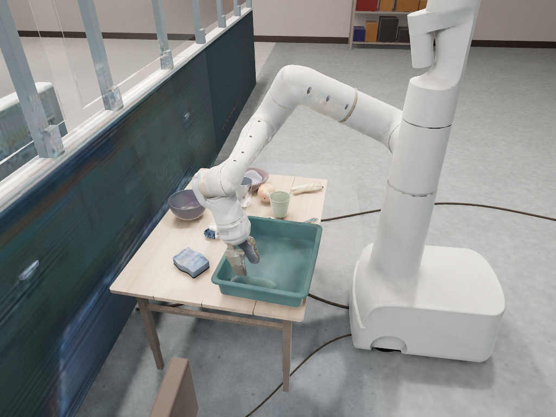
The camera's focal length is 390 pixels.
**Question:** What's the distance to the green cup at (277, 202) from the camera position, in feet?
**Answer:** It's about 4.7 feet away.

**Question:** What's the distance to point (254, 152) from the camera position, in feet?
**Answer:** It's about 3.6 feet away.

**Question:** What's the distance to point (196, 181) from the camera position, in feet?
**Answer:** It's about 3.4 feet away.

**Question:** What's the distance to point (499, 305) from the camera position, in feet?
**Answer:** It's about 4.4 feet away.

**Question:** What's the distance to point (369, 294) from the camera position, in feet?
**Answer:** It's about 4.6 feet away.

